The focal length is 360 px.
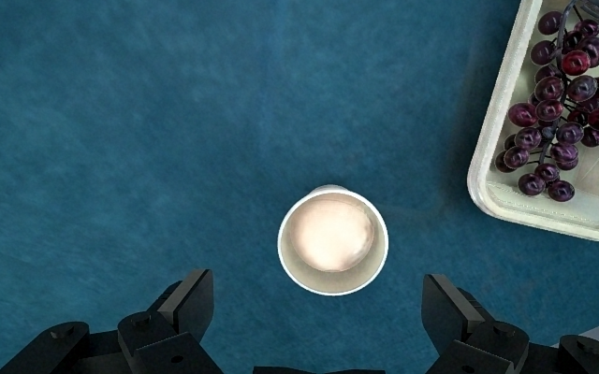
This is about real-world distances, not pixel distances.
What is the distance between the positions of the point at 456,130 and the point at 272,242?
185 mm

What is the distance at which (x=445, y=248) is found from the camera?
0.31 meters

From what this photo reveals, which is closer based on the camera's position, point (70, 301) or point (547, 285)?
point (547, 285)

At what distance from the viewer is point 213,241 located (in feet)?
1.07

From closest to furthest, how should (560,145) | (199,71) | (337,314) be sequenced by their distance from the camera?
1. (560,145)
2. (199,71)
3. (337,314)

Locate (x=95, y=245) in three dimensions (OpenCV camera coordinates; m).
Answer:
(-0.193, 0.055, 0.337)

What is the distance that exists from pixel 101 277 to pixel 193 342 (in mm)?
312

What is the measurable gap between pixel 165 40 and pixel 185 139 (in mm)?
84

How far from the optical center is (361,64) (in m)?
0.29

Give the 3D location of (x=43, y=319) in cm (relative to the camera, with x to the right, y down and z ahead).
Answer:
(-25.5, 13.2, 35.5)

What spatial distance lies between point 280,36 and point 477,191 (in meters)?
0.19

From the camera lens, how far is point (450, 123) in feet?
0.97

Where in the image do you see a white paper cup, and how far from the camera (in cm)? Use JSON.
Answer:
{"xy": [307, 279], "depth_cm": 25.0}

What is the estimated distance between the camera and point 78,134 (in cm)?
31.9

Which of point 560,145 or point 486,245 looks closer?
point 560,145

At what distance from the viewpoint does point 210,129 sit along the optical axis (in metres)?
0.31

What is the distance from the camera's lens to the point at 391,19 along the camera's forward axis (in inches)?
11.18

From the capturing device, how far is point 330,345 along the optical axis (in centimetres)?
33.7
